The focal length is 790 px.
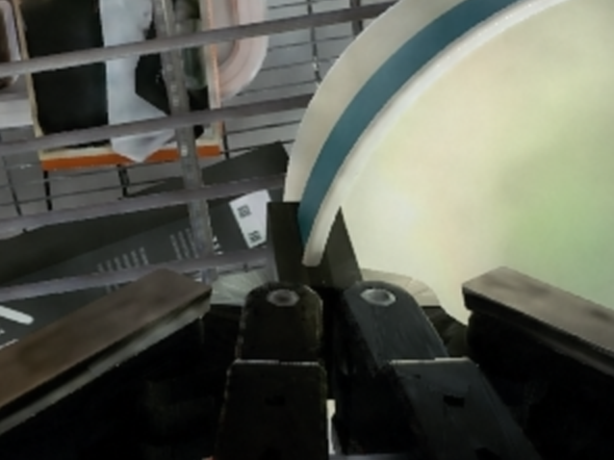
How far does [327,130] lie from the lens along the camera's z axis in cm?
15.5

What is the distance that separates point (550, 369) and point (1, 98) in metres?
0.563

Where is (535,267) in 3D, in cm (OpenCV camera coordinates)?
(5.8, 0.9, 20.9)

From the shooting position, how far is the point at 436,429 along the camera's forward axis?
0.087 meters

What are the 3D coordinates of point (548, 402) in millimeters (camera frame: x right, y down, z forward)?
(34, 24, 120)

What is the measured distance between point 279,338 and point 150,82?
17.51 inches

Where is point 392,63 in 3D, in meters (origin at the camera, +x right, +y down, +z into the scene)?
(0.015, -0.030, 0.139)

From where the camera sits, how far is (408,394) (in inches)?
3.64

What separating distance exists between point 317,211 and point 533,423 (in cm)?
4.6

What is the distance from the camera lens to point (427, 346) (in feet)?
0.356

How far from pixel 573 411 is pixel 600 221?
0.326ft

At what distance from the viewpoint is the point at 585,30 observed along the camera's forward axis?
0.605 feet

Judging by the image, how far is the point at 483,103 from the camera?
0.188m

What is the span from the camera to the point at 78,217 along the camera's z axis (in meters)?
0.199

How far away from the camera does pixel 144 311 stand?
0.107 m

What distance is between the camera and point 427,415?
0.293ft

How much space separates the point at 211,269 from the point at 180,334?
0.105 meters

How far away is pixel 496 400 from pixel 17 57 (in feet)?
1.838
